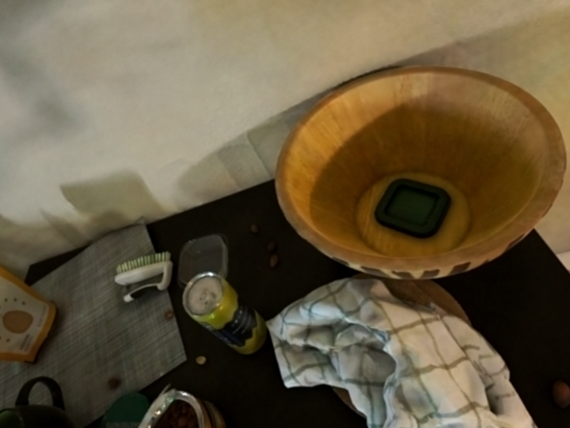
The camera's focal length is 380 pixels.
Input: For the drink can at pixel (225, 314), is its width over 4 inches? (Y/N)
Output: N.
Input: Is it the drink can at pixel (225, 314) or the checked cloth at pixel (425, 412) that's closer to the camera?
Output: The checked cloth.
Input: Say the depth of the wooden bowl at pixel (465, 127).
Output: 20.1 inches.
